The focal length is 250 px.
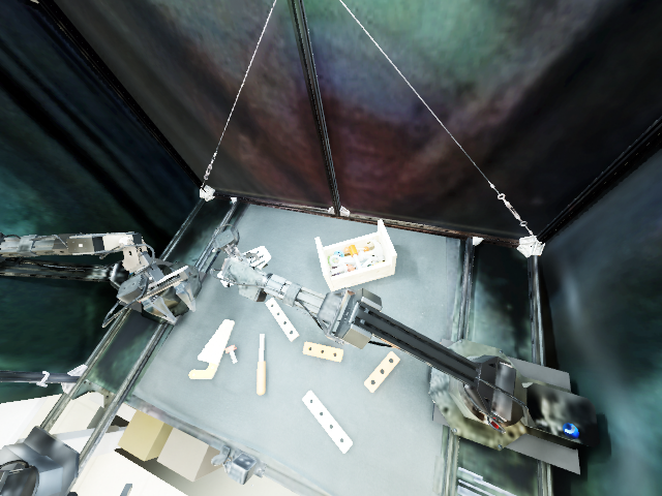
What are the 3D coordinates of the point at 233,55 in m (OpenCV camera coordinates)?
(-0.209, -0.412, 0.524)

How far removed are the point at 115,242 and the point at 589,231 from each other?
1057 millimetres

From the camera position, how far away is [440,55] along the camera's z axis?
416mm

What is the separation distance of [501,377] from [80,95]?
1.157m

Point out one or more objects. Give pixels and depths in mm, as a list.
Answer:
- screwdriver (260,388): 639 mm
- long pale board (336,435): 578 mm
- toy saw (216,348): 723 mm
- yellow-orange board (326,349): 674 mm
- wooden toolbox (352,279): 728 mm

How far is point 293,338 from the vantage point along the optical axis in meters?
0.704

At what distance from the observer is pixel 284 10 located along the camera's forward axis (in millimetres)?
429

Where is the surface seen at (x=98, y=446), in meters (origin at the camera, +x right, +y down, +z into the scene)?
(-0.946, 0.811, 0.999)

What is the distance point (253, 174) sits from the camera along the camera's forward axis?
0.864 meters

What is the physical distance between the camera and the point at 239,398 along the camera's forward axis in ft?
2.145

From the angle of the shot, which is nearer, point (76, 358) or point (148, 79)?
point (148, 79)

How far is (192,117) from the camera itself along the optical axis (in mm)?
718

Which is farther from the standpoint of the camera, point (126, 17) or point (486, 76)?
point (126, 17)

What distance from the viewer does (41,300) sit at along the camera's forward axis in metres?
0.643

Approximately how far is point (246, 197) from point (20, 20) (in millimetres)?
636

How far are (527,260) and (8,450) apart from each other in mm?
1464

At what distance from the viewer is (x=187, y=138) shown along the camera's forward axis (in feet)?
2.657

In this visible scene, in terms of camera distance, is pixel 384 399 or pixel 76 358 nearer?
pixel 384 399
